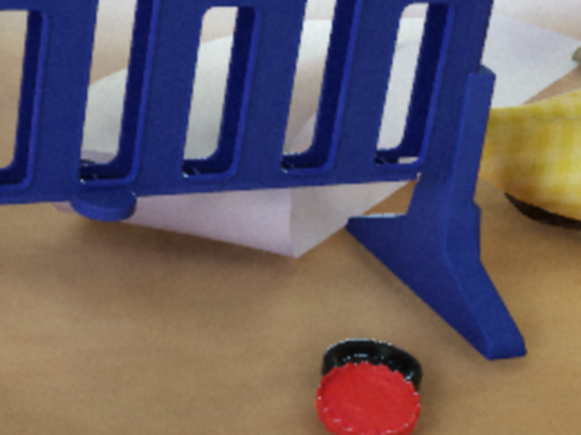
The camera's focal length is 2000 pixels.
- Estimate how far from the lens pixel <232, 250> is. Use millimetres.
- Looks like 706 millimeters.
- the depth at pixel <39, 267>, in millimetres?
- Pixel <39, 267> sits about 670 millimeters away.
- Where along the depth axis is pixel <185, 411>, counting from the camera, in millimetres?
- About 597 millimeters.
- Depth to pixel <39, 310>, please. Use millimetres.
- The depth is 642 millimeters.
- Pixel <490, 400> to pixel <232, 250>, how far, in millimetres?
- Estimated: 120 millimeters.
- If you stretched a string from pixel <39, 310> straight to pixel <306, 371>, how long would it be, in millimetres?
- Around 88 millimeters, point to point.
